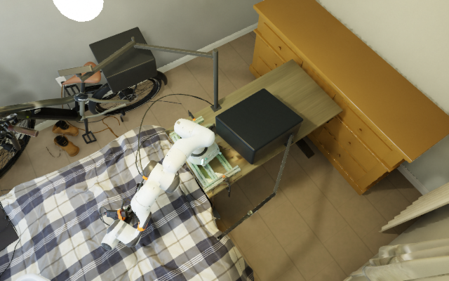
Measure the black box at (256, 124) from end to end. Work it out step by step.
Actual size ≈ 47.7 cm
Edges: (228, 144), (286, 105)
Size in pixels = √((286 − 228)² + (144 − 105)²) = 70 px
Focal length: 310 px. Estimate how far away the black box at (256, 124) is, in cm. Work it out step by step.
Depth = focal length × actual size / size in pixels = 310 × 47.7 / 70 = 211.2 cm
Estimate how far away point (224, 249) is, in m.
1.917
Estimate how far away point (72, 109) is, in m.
2.653
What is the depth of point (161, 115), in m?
3.164
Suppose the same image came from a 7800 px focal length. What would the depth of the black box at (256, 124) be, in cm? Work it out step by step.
Depth = focal length × actual size / size in pixels = 7800 × 47.7 / 70 = 5315.1 cm
